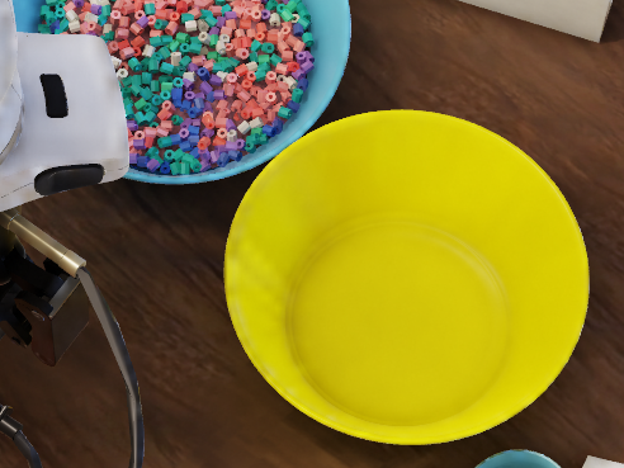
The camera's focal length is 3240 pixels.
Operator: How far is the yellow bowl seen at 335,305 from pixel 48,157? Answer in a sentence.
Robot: They're about 0.3 m apart.
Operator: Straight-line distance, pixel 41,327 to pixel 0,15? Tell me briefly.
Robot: roughly 0.2 m
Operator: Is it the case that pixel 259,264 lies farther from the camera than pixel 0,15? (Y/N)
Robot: Y
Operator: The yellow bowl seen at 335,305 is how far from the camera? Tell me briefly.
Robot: Looks like 1.6 m.
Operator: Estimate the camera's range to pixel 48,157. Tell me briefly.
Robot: 1.4 m, roughly.
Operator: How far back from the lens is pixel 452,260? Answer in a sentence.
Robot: That's 1.6 m.
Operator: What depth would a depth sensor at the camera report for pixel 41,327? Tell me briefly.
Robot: Close to 1.5 m.
